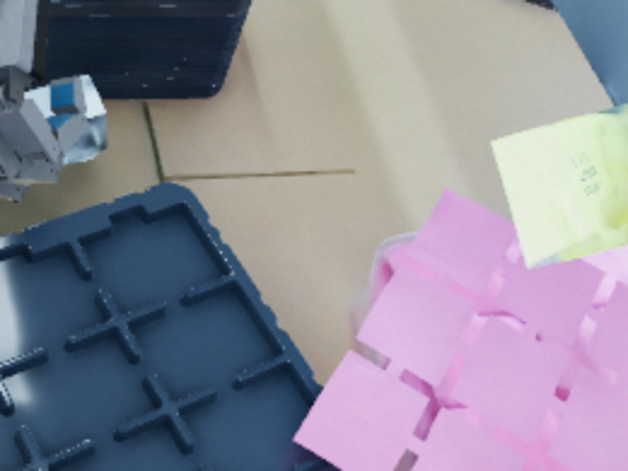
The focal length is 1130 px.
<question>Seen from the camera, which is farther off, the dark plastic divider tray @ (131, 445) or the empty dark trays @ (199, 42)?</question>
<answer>the empty dark trays</answer>
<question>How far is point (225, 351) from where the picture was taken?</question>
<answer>around 35.2 inches</answer>
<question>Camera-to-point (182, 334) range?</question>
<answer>around 35.1 inches</answer>
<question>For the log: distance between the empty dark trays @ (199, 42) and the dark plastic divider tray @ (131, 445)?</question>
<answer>around 17.5 inches</answer>
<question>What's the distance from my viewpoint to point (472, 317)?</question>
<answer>around 37.5 inches</answer>
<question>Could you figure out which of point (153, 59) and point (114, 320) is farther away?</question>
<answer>point (153, 59)</answer>
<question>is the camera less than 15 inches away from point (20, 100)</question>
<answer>no</answer>
